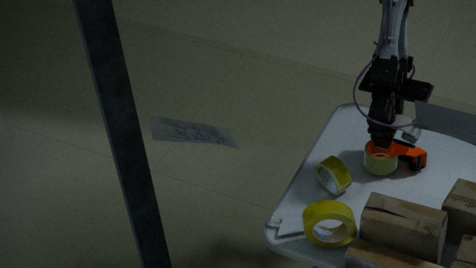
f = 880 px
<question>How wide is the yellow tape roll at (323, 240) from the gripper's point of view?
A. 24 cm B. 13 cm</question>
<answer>B</answer>
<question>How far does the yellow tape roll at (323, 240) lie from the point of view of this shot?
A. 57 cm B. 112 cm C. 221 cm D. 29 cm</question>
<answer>C</answer>
